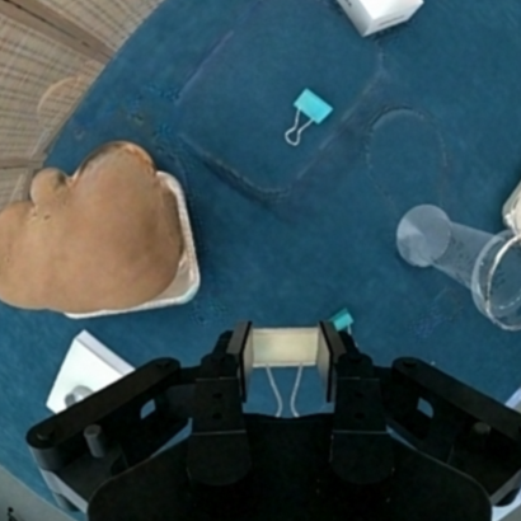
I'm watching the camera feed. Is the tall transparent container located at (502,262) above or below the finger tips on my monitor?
above
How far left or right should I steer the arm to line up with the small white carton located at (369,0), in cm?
right 7.6 cm
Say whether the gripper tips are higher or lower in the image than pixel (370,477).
higher
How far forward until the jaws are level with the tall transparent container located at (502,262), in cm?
7.9 cm
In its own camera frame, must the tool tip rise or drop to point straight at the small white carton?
up
